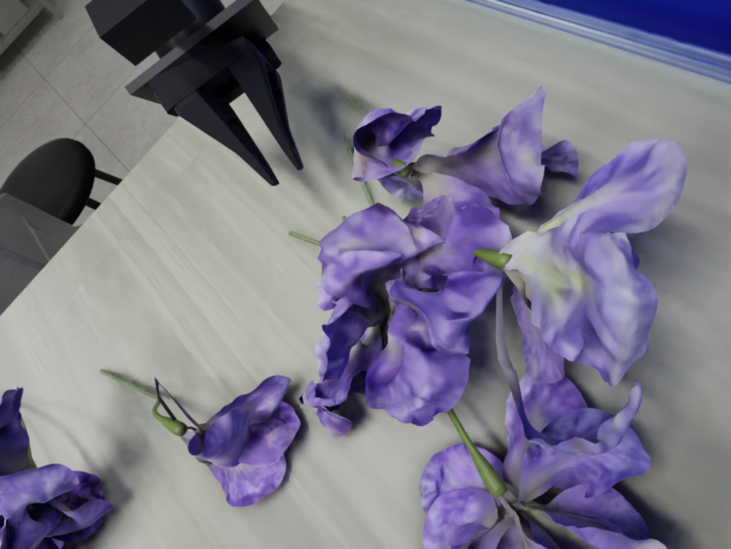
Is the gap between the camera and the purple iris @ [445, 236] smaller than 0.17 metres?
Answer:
no
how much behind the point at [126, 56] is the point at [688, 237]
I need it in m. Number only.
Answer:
0.048
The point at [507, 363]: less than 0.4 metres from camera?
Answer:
yes
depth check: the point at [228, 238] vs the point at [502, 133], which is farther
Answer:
point at [228, 238]
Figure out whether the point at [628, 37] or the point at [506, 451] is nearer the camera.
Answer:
point at [506, 451]
